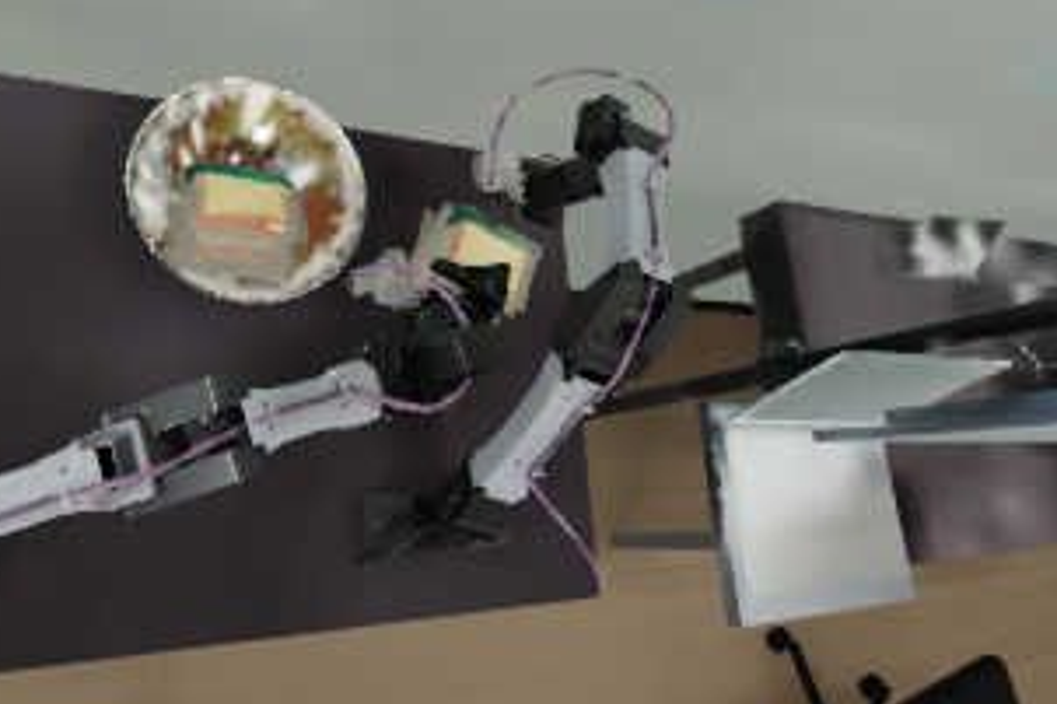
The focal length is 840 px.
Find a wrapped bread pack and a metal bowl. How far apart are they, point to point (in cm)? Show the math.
Wrapped bread pack: at (278, 204), depth ~ 105.5 cm
Metal bowl: at (260, 127), depth ~ 109.6 cm
Difference across the image ~ 10.7 cm
Depth difference = 109.6 - 105.5 = 4.1 cm
Distance = sqrt(difference across the image**2 + depth difference**2) = sqrt(10.7**2 + 4.1**2) = 11.5 cm
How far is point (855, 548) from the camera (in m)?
1.233
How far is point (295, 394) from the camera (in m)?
0.773
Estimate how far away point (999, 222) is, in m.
1.810
